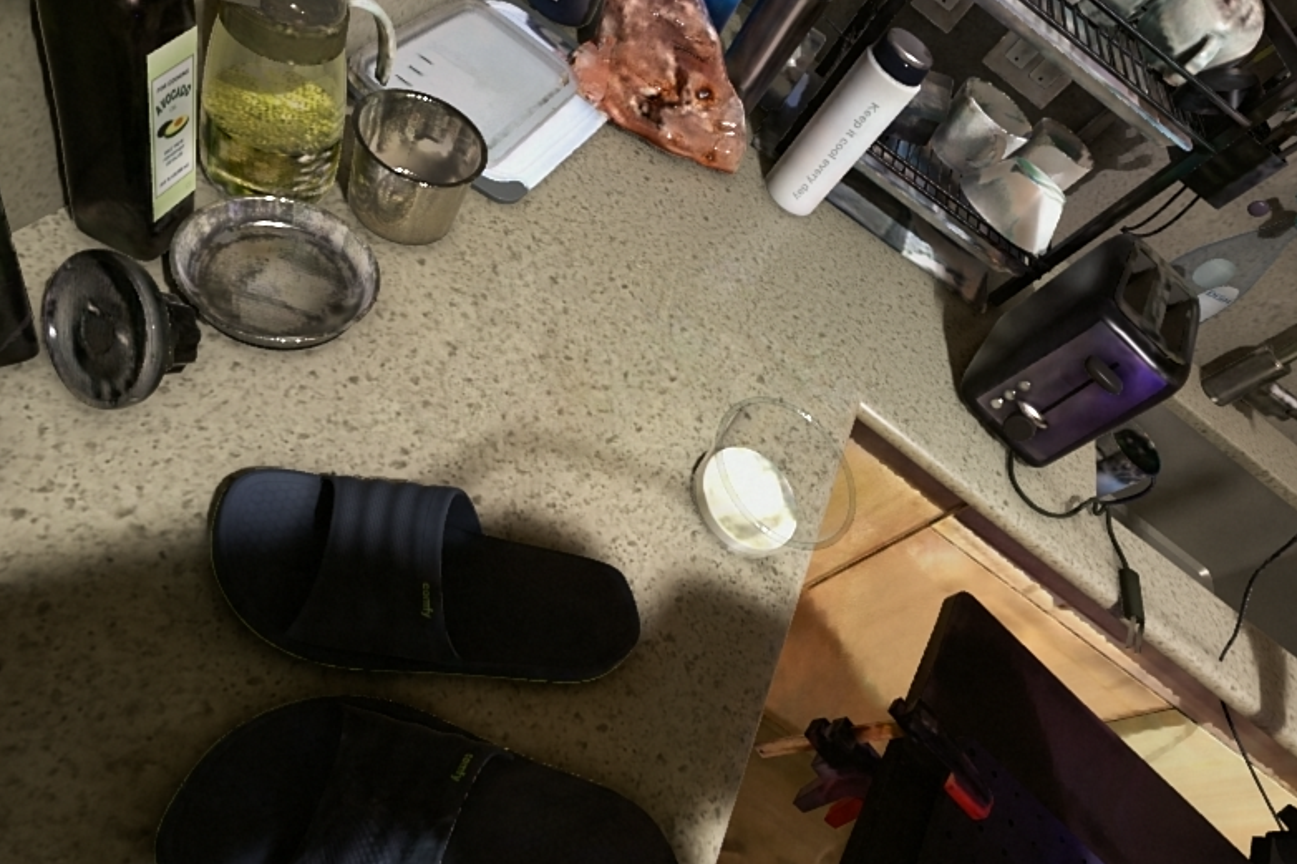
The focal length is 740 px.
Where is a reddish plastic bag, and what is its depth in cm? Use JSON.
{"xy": [684, 106], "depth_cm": 84.5}
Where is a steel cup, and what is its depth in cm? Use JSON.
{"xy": [395, 136], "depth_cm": 63.2}
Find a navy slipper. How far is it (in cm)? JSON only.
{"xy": [385, 597], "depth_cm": 41.8}
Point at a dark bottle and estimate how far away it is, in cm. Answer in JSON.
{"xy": [106, 68], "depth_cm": 39.7}
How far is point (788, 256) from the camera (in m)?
0.875
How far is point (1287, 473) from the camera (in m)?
1.204
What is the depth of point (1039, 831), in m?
0.610
